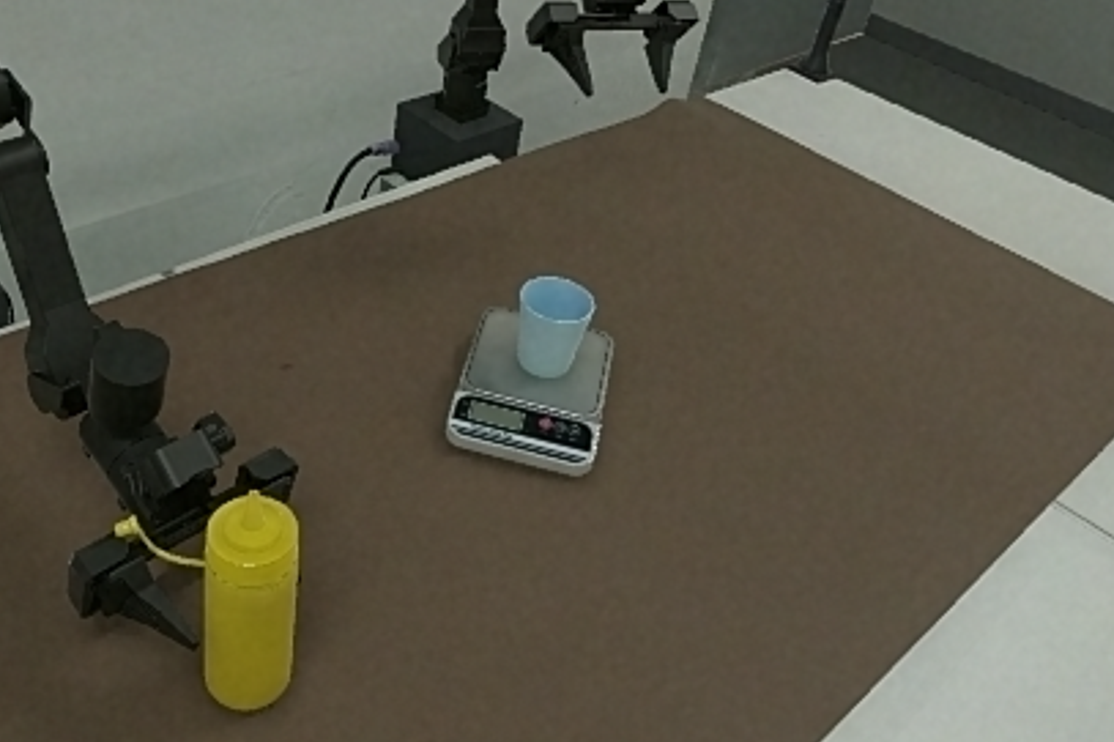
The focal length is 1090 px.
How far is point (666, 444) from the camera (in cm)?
111.8
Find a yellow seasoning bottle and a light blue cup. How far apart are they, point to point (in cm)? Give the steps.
Yellow seasoning bottle: pixel (231, 674), depth ≈ 79.1 cm
Light blue cup: pixel (540, 299), depth ≈ 114.5 cm
Offset in the image plane ≈ 35.8 cm
Depth offset = 114.5 − 79.1 = 35.4 cm
Distance = √(offset in the image plane² + depth offset²) = √(35.8² + 35.4²) = 50.3 cm
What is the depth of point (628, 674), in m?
0.885
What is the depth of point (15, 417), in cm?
104.1
